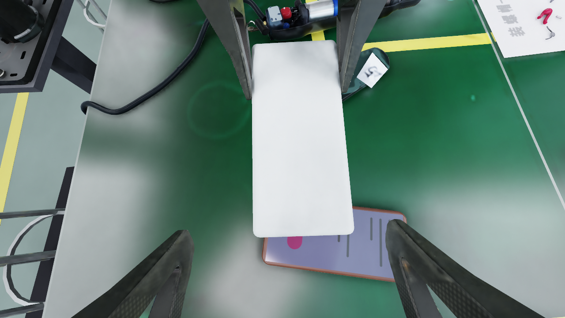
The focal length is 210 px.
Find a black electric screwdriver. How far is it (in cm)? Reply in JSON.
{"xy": [317, 22], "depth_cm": 29.9}
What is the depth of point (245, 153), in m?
0.278
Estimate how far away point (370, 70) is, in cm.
29.7
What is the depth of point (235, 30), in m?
0.132
